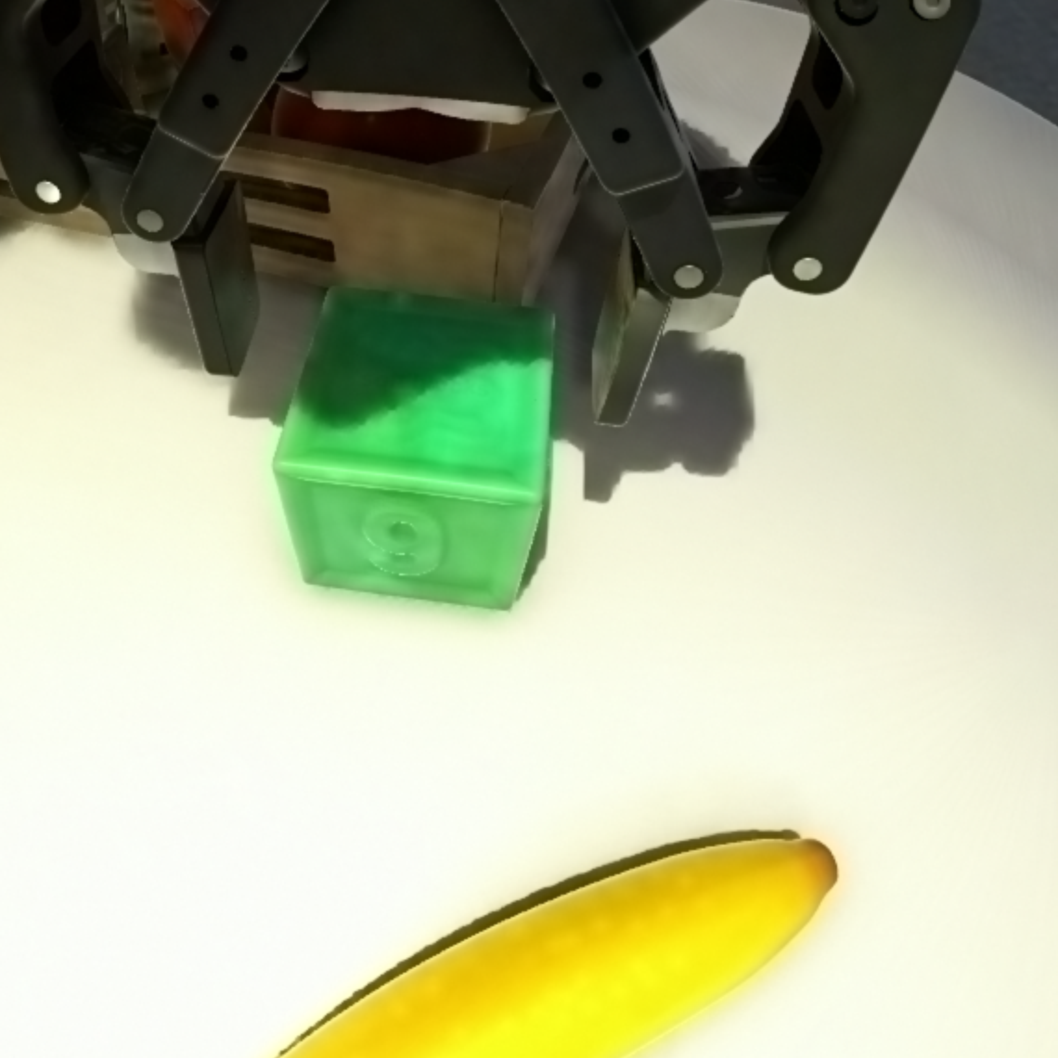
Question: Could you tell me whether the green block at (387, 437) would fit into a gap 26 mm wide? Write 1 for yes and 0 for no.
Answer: 0

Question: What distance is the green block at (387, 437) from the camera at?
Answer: About 157 mm from the camera.

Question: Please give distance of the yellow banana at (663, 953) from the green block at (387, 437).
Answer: roughly 114 mm

